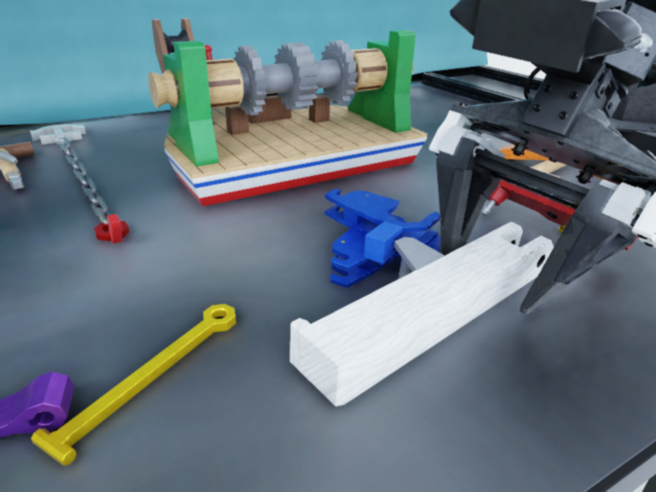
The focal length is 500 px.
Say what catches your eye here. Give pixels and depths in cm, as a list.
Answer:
- green angular bracket (192, 92): 43.6 cm
- blue toy bracket (379, 223): 37.8 cm
- toy ship windlass (291, 83): 50.5 cm
- chain (65, 130): 65.3 cm
- rod (96, 412): 25.0 cm
- post (388, 322): 27.8 cm

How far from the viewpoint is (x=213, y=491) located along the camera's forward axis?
0.223 meters

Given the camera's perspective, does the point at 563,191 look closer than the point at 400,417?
No

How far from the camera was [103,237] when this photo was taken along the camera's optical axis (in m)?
0.411

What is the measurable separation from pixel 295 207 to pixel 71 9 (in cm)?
43.9

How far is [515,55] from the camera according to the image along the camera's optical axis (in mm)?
242

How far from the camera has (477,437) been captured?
0.252m

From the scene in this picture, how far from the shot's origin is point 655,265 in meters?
0.402

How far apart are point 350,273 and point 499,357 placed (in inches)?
4.74

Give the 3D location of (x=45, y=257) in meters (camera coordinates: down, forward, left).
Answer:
(0.009, 0.389, 0.220)

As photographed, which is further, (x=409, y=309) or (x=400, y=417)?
(x=409, y=309)

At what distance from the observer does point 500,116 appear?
31.8cm

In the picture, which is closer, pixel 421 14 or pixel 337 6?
pixel 337 6

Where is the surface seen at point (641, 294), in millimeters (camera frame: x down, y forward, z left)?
(35, 366, -230)

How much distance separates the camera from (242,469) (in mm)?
233

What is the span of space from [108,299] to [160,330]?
5.6cm

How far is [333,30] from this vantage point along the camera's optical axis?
33.32 inches

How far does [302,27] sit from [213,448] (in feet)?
2.409
